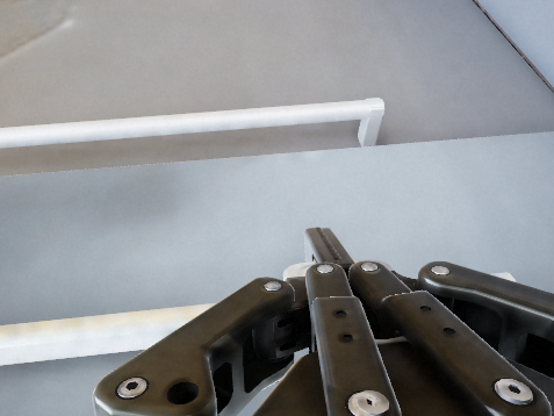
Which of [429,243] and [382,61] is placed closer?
[429,243]

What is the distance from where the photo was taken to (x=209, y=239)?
8.69 inches

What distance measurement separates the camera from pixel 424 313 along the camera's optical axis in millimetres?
97

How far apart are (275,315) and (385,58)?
33.0 cm

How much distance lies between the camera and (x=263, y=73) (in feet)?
1.20

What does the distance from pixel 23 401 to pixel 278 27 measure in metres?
0.37

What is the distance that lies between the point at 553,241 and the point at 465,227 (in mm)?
45

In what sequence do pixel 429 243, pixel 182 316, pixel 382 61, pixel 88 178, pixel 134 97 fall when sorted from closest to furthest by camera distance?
pixel 182 316 → pixel 429 243 → pixel 88 178 → pixel 134 97 → pixel 382 61

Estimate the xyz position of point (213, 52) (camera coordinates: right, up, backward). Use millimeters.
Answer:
(-59, 142, -385)

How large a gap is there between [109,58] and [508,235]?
0.35m

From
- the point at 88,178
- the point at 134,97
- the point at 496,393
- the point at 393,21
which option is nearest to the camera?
the point at 496,393

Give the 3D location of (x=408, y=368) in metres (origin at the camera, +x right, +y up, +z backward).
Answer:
(0.027, -0.034, -0.088)

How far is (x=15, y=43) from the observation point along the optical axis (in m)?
0.39

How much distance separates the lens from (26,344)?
0.490ft

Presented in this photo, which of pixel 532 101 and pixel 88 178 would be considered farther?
pixel 532 101

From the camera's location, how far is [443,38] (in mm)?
403

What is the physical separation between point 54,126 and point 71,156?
36 millimetres

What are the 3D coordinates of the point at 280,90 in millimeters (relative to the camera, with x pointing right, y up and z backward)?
(3, 98, -351)

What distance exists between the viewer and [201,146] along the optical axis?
30.8 cm

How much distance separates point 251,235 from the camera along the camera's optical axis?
0.22m

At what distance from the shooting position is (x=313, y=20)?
16.64 inches

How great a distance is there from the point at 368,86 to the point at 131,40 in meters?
0.23
